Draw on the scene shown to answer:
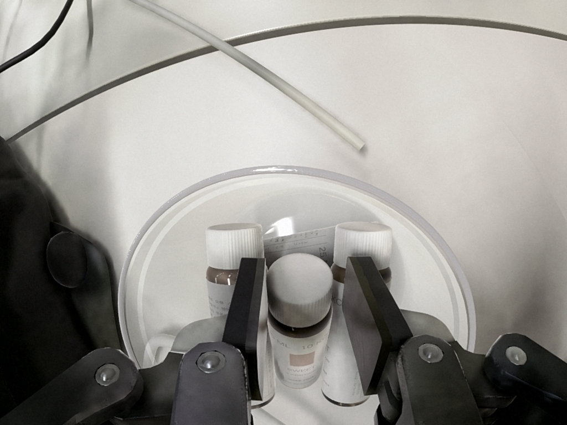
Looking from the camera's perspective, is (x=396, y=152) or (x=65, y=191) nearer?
(x=396, y=152)

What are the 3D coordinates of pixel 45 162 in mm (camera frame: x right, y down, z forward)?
(-187, -40, 171)

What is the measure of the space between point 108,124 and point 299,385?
0.612 feet

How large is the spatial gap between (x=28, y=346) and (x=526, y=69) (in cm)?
34.5

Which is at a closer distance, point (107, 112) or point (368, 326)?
point (368, 326)

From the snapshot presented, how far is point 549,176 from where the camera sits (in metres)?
0.12

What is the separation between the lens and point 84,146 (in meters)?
0.16

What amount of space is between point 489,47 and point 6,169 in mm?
331

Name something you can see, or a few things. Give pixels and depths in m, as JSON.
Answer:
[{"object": "small bottle", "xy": [293, 339], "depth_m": 0.090}]

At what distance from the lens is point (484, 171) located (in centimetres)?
12.3

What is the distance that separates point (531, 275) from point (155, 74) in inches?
9.99

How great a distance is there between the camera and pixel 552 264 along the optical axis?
0.394 ft

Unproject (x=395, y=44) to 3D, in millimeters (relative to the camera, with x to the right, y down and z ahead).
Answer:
(57, -85, 122)

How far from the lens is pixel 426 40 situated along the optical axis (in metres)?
0.12

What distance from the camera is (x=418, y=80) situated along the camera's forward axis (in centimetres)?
12.3

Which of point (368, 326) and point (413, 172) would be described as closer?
point (368, 326)

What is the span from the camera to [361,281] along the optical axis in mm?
73

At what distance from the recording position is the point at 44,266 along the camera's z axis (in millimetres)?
142
